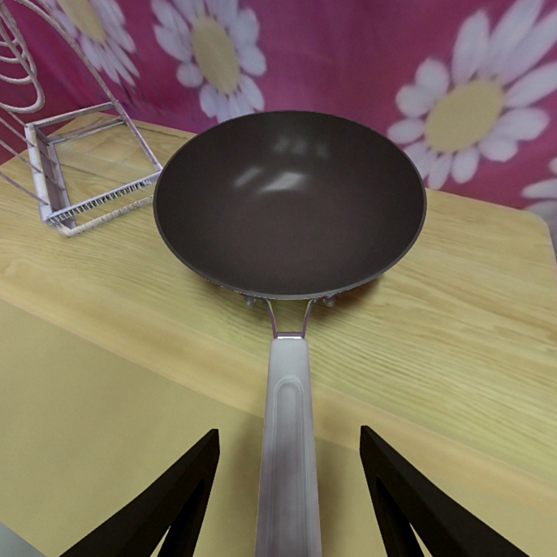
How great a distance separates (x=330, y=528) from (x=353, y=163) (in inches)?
17.45

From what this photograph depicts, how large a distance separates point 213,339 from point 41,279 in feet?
0.932

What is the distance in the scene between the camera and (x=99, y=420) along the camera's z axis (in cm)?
20.6

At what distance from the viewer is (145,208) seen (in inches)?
14.02

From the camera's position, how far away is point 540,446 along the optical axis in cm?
15.9

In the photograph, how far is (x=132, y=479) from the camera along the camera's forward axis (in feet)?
0.591

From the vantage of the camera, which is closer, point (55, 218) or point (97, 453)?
point (97, 453)

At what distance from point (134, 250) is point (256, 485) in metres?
0.350

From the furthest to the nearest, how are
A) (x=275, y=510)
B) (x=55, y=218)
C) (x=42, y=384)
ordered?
(x=55, y=218), (x=42, y=384), (x=275, y=510)

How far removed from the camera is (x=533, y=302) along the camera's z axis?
22.5 centimetres

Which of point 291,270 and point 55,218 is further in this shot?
point 55,218

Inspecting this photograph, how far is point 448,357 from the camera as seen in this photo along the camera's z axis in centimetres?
20.3

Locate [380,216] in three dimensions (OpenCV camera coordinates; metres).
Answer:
(0.151, -0.088, 0.257)

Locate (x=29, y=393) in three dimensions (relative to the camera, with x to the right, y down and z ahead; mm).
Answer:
(-281, 134, 225)

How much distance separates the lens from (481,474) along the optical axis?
6.08 inches

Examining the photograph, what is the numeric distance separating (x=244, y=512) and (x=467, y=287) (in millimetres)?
376

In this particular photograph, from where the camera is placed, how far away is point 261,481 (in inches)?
3.54
